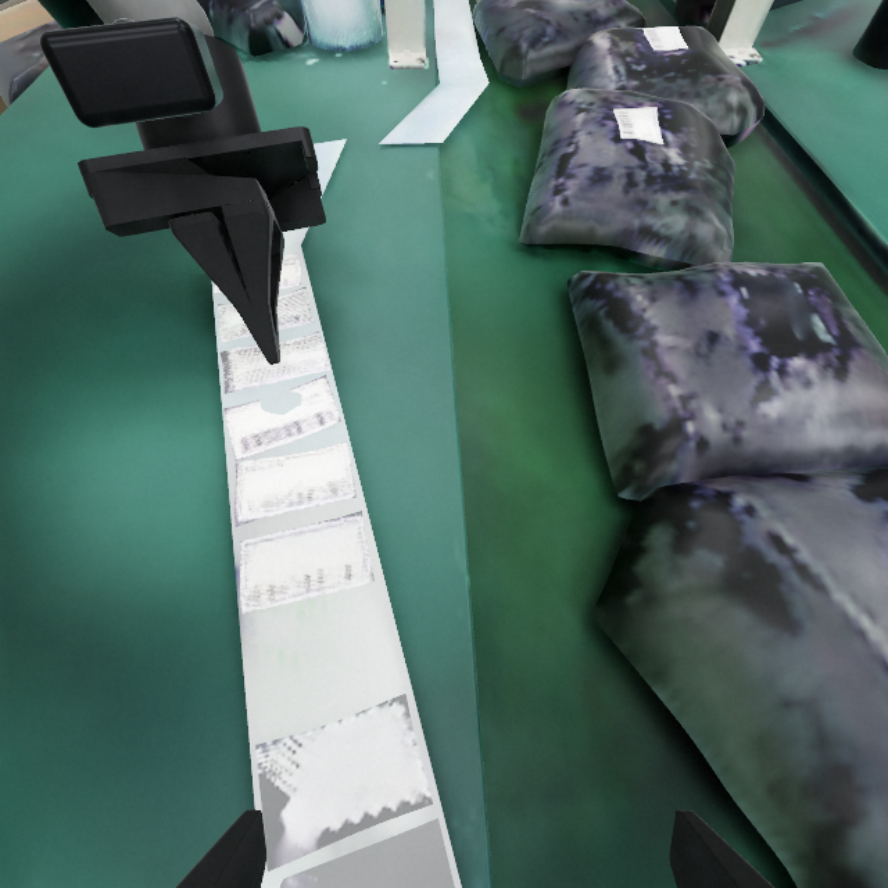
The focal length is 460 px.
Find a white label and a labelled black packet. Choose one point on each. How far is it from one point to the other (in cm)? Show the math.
White label: at (333, 547), depth ~ 20.9 cm
Labelled black packet: at (608, 150), depth ~ 34.8 cm
Gap in the image plane ~ 32.0 cm
Depth gap = 34.8 - 20.9 = 13.9 cm
Total distance = sqrt(gap in the image plane**2 + depth gap**2) = sqrt(32.0**2 + 13.9**2) = 34.9 cm
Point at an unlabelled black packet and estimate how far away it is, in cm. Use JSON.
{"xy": [669, 393], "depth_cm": 23.7}
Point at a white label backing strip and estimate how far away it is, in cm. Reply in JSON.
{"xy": [336, 636], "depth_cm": 19.0}
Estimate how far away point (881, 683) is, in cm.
15.7
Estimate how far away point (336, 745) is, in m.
0.169
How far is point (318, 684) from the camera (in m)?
0.181
